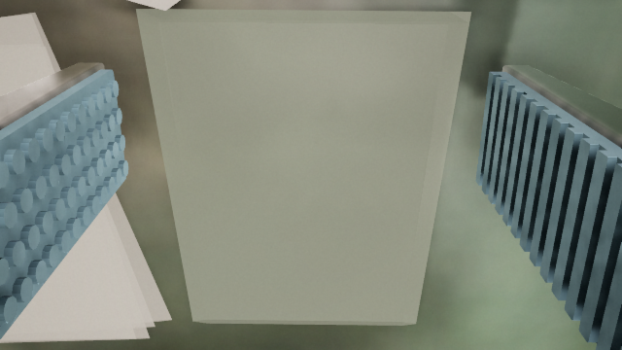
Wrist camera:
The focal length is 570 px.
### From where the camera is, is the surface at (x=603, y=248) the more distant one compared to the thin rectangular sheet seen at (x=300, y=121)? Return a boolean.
false

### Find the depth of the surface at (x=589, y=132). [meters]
Close to 0.071 m.

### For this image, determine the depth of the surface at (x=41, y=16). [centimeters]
Roughly 11.0 cm from the viewpoint.

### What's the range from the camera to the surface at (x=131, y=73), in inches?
4.6 in, roughly.

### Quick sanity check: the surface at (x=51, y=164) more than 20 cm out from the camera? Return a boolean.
false

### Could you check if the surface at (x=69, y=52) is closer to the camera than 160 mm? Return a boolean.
true

